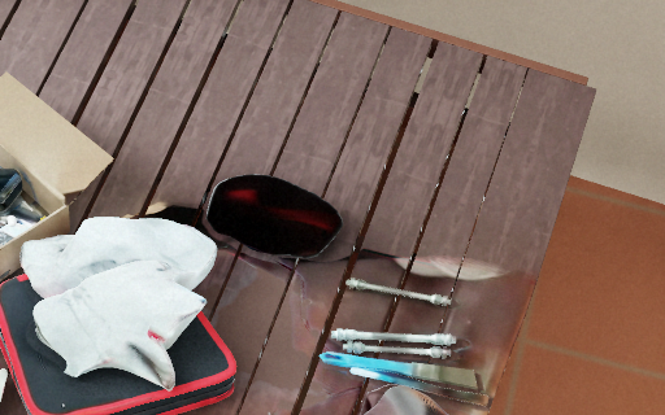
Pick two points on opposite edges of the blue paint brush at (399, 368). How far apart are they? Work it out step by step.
Actual span ≈ 20.1 cm
Opposite edges: (319, 357), (475, 379)
Span in the image = √((475 - 319)² + (379 - 357)²) = 158 px
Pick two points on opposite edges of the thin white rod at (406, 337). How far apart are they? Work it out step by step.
Actual span ≈ 15.9 cm
Opposite edges: (332, 334), (455, 340)
Span in the image = √((455 - 332)² + (340 - 334)²) = 123 px
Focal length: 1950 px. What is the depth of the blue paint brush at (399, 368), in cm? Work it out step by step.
Depth = focal length × actual span / span in the image = 1950 × 20.1 / 158 = 248.1 cm
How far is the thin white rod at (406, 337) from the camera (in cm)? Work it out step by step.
Depth = focal length × actual span / span in the image = 1950 × 15.9 / 123 = 252.1 cm
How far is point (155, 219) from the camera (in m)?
2.48
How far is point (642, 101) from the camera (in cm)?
334.4
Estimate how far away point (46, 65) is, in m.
2.72
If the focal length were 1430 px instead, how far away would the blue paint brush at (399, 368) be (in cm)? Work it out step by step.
Depth = focal length × actual span / span in the image = 1430 × 20.1 / 158 = 181.9 cm
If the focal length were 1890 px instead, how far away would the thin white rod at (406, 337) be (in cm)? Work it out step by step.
Depth = focal length × actual span / span in the image = 1890 × 15.9 / 123 = 244.3 cm
